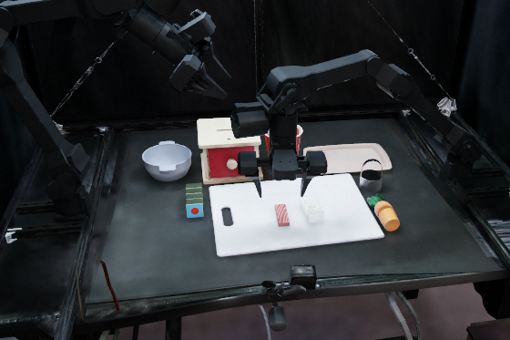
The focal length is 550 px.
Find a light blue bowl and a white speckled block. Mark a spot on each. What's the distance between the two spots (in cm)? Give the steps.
Light blue bowl: pixel (166, 156), depth: about 142.9 cm
White speckled block: pixel (317, 213), depth: about 122.2 cm
Offset in the image plane: about 42.2 cm
Depth offset = 142.9 - 122.2 = 20.7 cm
Distance = sqrt(offset in the image plane^2 + depth offset^2) = sqrt(42.2^2 + 20.7^2) = 47.0 cm
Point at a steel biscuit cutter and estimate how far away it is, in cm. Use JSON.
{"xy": [371, 176], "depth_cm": 139.5}
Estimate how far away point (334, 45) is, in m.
1.577
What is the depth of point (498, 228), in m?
1.254
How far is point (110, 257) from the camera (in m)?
1.120
